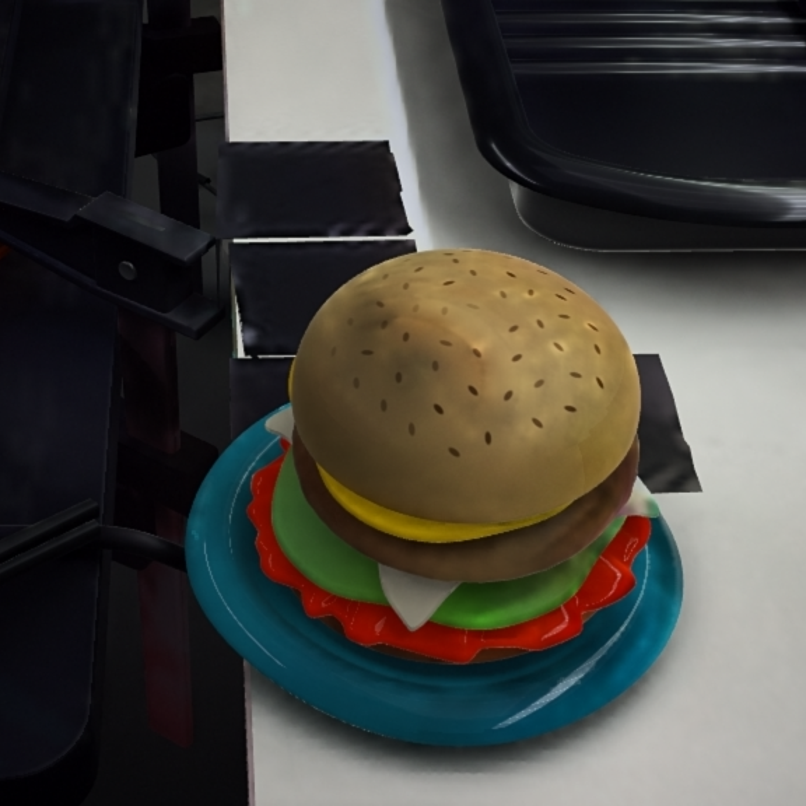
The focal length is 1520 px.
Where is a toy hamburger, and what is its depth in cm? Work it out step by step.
Location: (412, 475)
Opposite edges: (399, 657), (530, 261)
Span in the image = sqrt((530 - 399)^2 + (657 - 261)^2) = 417 px
Physical span: about 7.9 cm
Depth = focal length * physical span / span in the image = 1520 * 7.9 / 417 = 28.8 cm
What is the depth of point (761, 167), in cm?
45.7
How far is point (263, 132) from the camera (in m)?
0.46
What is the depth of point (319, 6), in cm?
52.5
